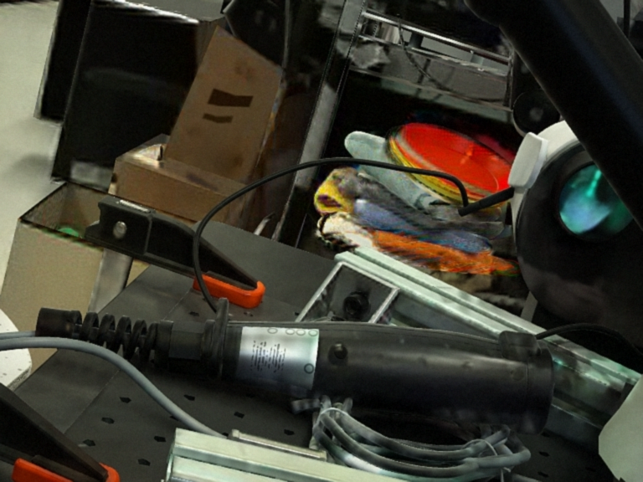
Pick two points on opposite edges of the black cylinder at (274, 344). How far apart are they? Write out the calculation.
Physical size ≈ 25.2 cm
Edges: (41, 308), (553, 388)
Apparent size = sqrt((553 - 41)^2 + (388 - 308)^2) = 518 px
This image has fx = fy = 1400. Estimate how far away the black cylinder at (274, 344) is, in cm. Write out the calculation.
Distance = focal length * physical size / apparent size = 1400 * 25.2 / 518 = 68.1 cm
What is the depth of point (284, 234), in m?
1.770
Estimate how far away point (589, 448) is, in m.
0.751
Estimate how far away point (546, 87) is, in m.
0.247
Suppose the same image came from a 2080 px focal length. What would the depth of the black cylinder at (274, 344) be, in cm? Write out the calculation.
Distance = focal length * physical size / apparent size = 2080 * 25.2 / 518 = 101.2 cm
